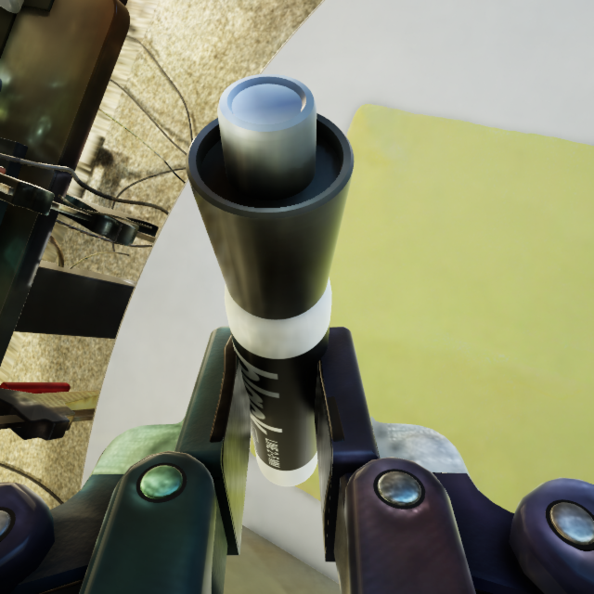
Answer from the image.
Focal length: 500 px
From the viewpoint of this photo, pixel x=134, y=414 is 0.490 m away.
The cord at x=52, y=168 sits deeper in the scene than pixel x=536, y=393, by 0.108 m.
In this image, the depth of pixel x=201, y=355 is roughly 0.465 m.
The depth of pixel x=417, y=227 is 0.389 m.
